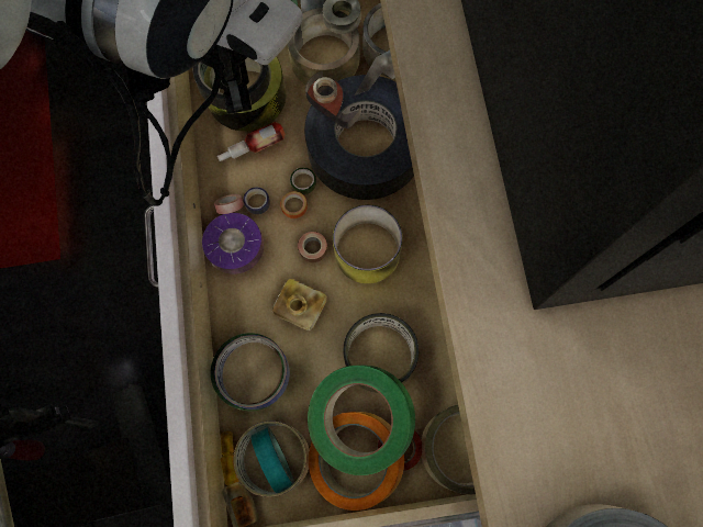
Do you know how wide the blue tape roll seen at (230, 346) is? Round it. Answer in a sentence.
The blue tape roll seen at (230, 346) is roughly 0.08 m across.
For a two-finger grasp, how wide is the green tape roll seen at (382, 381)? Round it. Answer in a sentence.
The physical width of the green tape roll seen at (382, 381) comes out to 0.12 m.
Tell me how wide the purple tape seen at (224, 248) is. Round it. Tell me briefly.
The purple tape seen at (224, 248) is roughly 0.08 m across.
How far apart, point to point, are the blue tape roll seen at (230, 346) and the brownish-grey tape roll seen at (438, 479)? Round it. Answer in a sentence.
As the crow flies, the blue tape roll seen at (230, 346) to the brownish-grey tape roll seen at (438, 479) is 0.27 m.
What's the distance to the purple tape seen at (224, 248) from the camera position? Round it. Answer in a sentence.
The range from the camera to the purple tape seen at (224, 248) is 0.82 m.
